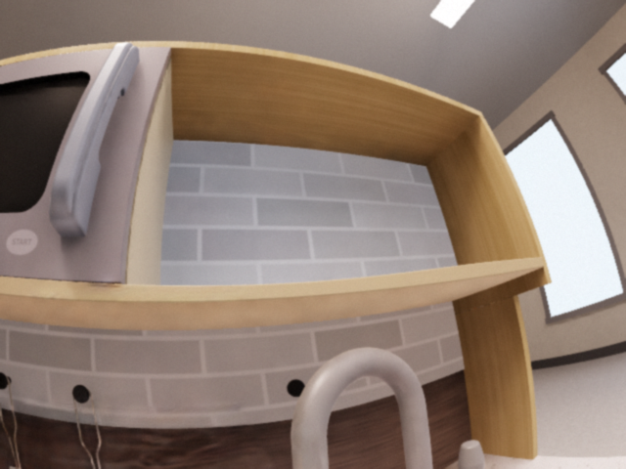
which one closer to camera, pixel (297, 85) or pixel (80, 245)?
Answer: pixel (80, 245)
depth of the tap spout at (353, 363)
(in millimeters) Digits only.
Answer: 147
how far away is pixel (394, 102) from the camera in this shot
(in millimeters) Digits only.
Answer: 296
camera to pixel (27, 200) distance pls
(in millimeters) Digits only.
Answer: 117
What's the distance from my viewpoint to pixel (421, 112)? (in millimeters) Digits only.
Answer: 315
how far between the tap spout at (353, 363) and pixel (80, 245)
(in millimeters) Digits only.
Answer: 157
